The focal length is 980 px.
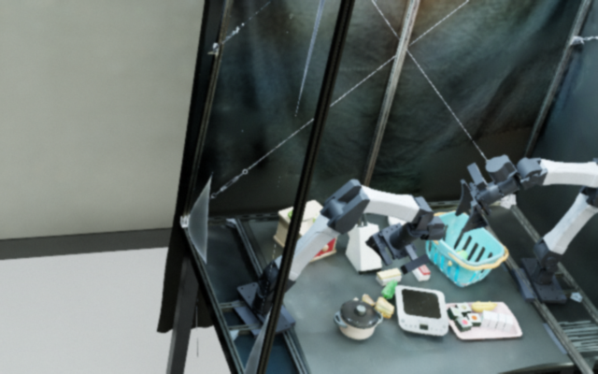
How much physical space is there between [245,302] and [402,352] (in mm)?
472

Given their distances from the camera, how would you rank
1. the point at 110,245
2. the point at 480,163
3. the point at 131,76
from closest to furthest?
the point at 480,163, the point at 131,76, the point at 110,245

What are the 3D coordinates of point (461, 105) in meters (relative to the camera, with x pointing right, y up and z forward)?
(0.525, 0.265, 3.173)

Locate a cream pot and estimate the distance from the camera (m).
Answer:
(354, 335), 2.791 m

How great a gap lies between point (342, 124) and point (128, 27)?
0.918m

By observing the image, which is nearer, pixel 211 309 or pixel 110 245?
pixel 211 309

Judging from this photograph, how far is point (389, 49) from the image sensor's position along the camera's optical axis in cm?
293.8

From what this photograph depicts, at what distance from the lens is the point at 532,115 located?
3.308m

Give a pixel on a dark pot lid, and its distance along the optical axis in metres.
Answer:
[358,312], 2.794 metres

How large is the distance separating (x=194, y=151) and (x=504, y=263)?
1098 millimetres

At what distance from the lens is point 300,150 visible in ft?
10.067

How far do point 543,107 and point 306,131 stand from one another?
83.5 centimetres

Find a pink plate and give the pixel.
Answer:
[476,334]

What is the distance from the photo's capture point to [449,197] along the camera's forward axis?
3.431m

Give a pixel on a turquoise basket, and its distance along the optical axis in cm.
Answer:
[460,272], 303.6 cm

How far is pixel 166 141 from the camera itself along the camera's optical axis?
12.537 ft

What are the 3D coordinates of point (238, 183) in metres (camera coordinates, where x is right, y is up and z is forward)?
(-0.189, 0.010, 3.071)

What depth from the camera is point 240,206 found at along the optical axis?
3.131 meters

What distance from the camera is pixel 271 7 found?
2715 millimetres

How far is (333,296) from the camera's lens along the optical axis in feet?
9.654

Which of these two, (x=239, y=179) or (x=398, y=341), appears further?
(x=239, y=179)
